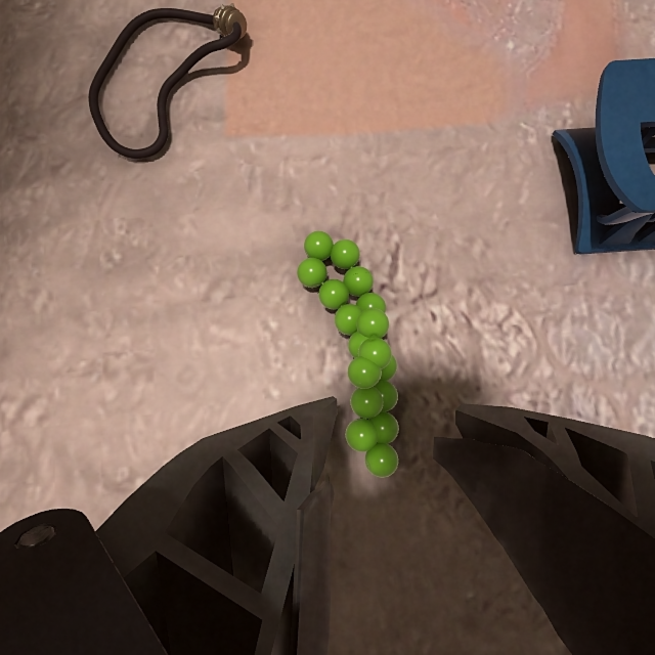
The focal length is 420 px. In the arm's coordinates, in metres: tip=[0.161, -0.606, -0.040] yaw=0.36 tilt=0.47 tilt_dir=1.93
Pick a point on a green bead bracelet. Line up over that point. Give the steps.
Green bead bracelet: at (372, 366)
Spot straight below the gripper: (377, 430)
Gap right in the image ≈ -0.003 m
Gap up in the image ≈ 0.018 m
Image right, in the arm's axes = (cos(yaw), sin(yaw)) = (cos(0.36), sin(0.36)) = (0.936, 0.352)
Image up, in the arm's axes = (-sin(yaw), cos(yaw)) = (-0.352, 0.936)
Move = gap right · image right + gap up · image up = -0.003 · (0.936, 0.352) + 0.018 · (-0.352, 0.936) = (-0.009, 0.016) m
Target = tip + move = (0.161, -0.606) + (-0.009, 0.016) = (0.152, -0.590) m
Length of the move = √((-0.009)² + 0.016²) = 0.018 m
Lined up before moving (within 0.02 m)? 0.018 < 0.02, so yes
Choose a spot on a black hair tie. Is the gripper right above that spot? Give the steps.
Black hair tie: at (233, 29)
Spot straight below the gripper: (377, 430)
Gap right in the image ≈ -0.048 m
Gap up in the image ≈ 0.140 m
Image right, in the arm's axes = (cos(yaw), sin(yaw)) = (cos(0.36), sin(0.36)) = (0.936, 0.352)
Image up, in the arm's axes = (-sin(yaw), cos(yaw)) = (-0.352, 0.936)
Move = gap right · image right + gap up · image up = -0.048 · (0.936, 0.352) + 0.140 · (-0.352, 0.936) = (-0.094, 0.114) m
Target = tip + move = (0.161, -0.606) + (-0.094, 0.114) = (0.067, -0.492) m
Length of the move = √((-0.094)² + 0.114²) = 0.148 m
Lined up (within 0.02 m)? 0.148 ≥ 0.02, so no
